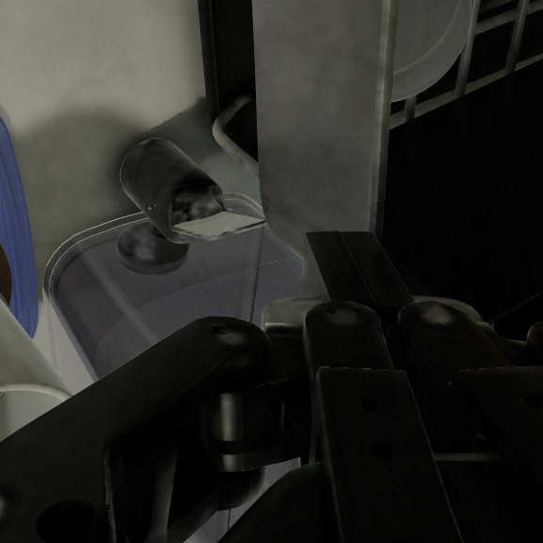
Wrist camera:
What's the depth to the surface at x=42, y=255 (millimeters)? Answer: Roughly 353 mm.
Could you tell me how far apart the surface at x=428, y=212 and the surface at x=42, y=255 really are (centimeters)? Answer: Just about 17.2 cm.
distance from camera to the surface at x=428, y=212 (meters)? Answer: Looks like 0.303 m.
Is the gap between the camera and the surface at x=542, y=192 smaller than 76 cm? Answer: Yes
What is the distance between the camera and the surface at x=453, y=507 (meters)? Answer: Its depth is about 0.092 m.
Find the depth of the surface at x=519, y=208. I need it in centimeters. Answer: Looks like 30.1 cm.
